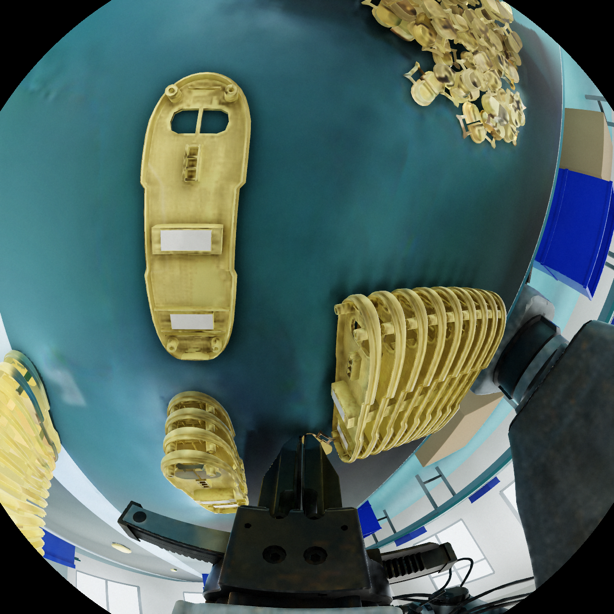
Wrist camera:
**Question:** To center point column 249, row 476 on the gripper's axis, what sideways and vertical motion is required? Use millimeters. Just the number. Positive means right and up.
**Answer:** [-40, -51]

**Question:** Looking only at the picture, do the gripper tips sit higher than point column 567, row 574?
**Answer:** yes

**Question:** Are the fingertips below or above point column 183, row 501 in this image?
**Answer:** above

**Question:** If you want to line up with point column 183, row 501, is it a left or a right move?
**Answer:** left

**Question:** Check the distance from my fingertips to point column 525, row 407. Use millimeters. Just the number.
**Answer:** 189

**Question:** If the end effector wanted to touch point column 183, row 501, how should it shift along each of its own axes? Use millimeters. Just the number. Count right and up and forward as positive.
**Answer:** [-109, -103, 7]

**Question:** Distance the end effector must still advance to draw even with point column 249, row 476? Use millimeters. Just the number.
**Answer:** 9

